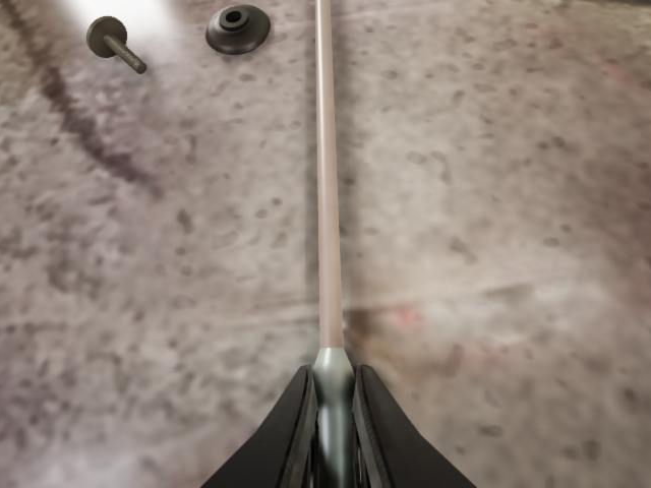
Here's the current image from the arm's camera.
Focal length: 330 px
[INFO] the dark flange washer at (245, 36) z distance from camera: 15.1 cm
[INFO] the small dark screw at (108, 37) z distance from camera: 14.9 cm
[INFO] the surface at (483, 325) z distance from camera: 10.6 cm
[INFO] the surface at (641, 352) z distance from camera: 10.0 cm
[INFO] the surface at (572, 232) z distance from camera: 11.4 cm
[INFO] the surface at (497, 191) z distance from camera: 12.1 cm
